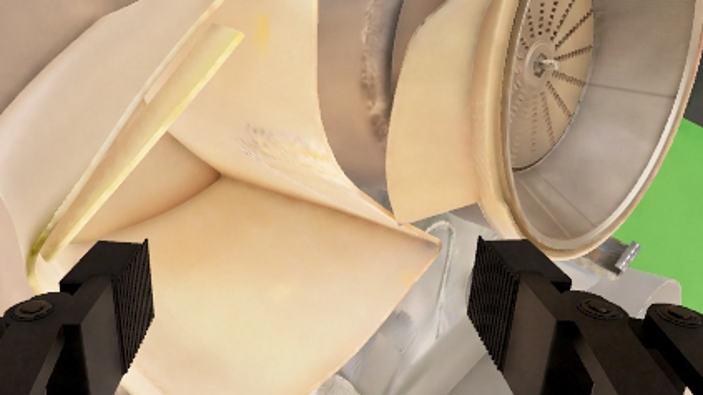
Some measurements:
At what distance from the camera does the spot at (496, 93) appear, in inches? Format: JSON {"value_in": 8.4}
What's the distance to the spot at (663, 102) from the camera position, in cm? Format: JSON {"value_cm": 33.2}
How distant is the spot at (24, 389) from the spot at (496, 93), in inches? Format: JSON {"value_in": 7.6}
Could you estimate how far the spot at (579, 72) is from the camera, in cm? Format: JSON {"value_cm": 32.9}
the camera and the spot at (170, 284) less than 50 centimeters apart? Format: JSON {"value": true}
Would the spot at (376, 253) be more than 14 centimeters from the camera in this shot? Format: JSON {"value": true}
